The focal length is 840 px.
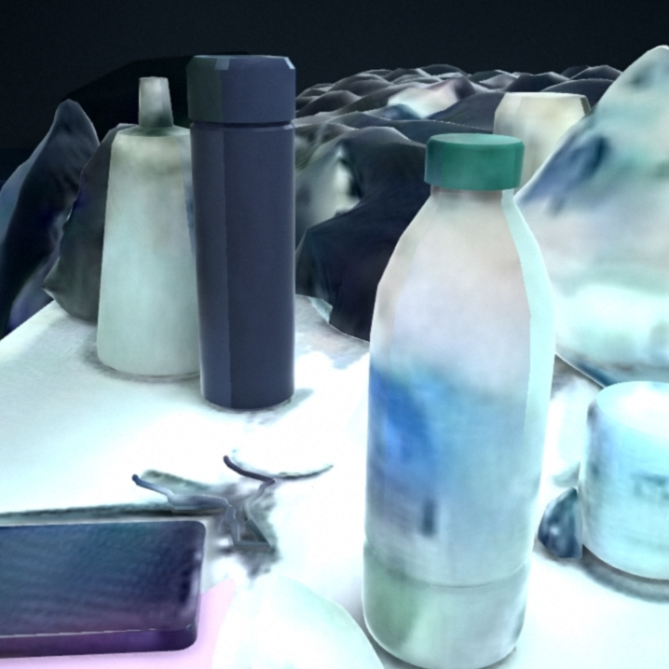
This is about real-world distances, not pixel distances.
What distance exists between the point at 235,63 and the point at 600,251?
10.34 inches

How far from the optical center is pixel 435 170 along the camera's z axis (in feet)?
0.946

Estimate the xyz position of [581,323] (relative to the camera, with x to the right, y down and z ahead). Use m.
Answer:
(0.172, -0.007, 0.588)

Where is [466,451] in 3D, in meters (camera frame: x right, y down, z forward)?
(0.046, 0.041, 0.297)

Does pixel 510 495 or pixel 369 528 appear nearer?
pixel 510 495

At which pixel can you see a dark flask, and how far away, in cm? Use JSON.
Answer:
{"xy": [240, 259], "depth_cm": 52.0}

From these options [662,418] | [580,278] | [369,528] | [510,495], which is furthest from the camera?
[580,278]

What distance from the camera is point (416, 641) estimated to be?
12.94 inches

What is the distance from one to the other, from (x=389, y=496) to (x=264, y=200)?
0.249m

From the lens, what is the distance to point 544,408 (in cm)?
30.8

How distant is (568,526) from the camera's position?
406 mm

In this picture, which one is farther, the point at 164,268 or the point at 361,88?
the point at 361,88

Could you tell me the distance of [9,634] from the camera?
33.5cm

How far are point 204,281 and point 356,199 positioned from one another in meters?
0.346

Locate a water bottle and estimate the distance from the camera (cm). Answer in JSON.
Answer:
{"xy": [473, 377], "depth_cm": 28.7}

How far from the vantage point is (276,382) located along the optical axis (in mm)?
557

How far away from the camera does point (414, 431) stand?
0.301 metres

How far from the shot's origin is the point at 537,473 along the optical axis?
1.042 ft

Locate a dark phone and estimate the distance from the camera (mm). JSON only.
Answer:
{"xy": [154, 594], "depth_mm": 360}

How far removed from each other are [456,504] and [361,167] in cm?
60.2
